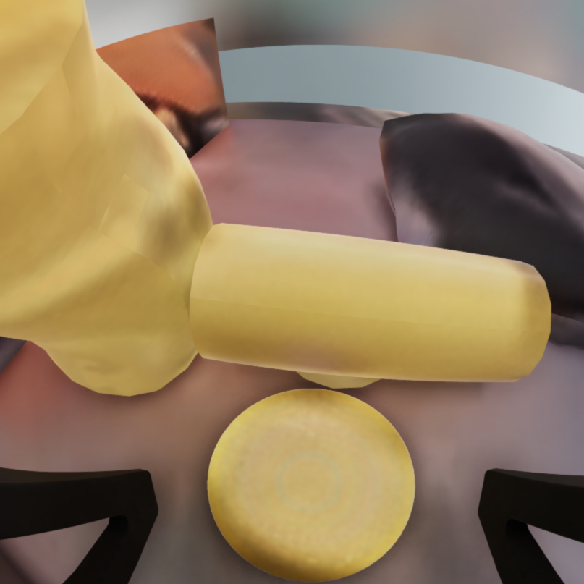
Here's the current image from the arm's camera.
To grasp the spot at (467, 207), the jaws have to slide right.
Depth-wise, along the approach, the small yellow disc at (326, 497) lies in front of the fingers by seven millimetres.
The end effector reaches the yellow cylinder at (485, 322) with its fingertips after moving forty-three millimetres to the right, forty-four millimetres up and eight millimetres forward.
